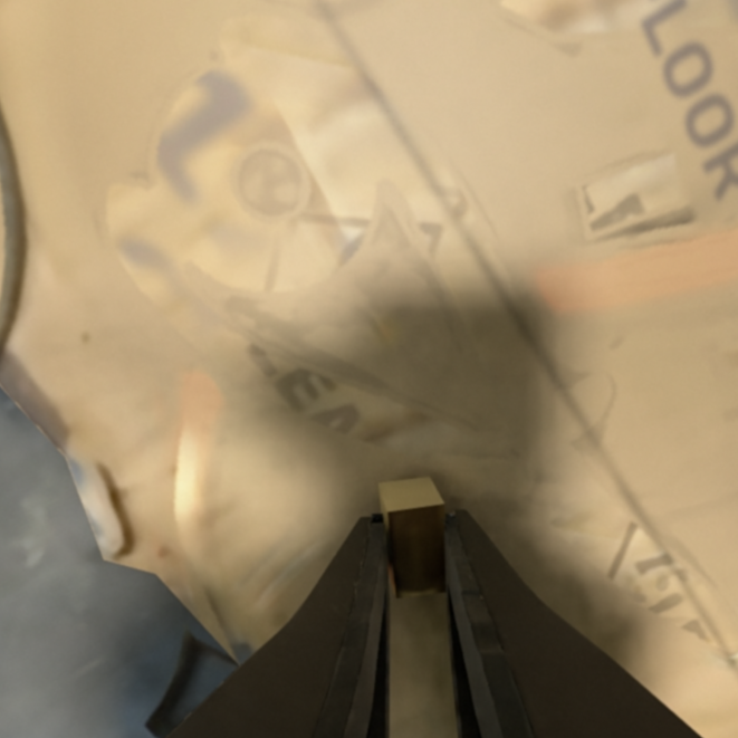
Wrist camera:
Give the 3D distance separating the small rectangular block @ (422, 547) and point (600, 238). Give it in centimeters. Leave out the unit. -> 6.7
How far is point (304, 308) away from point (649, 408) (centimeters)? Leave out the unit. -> 7.3
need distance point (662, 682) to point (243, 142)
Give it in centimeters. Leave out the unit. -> 15.1
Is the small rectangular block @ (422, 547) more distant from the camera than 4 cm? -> yes
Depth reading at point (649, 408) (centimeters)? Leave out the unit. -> 9.6
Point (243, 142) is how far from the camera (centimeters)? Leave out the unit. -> 8.8
